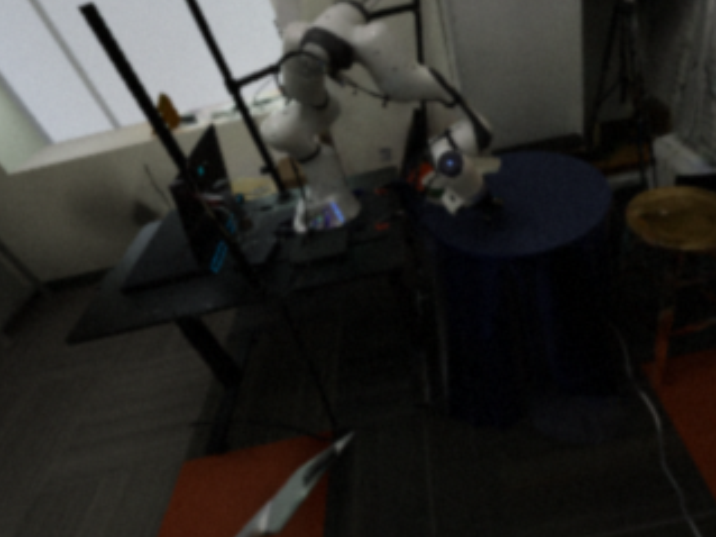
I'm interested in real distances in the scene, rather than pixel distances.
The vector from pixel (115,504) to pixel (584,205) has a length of 203 centimeters.
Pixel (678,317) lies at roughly 173 centimeters from the camera.
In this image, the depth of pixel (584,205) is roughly 131 centimeters.
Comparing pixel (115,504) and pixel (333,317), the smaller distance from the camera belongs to pixel (115,504).
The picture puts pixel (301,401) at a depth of 209 centimeters.
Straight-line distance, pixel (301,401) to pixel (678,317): 161 centimeters.
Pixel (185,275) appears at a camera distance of 156 centimeters.
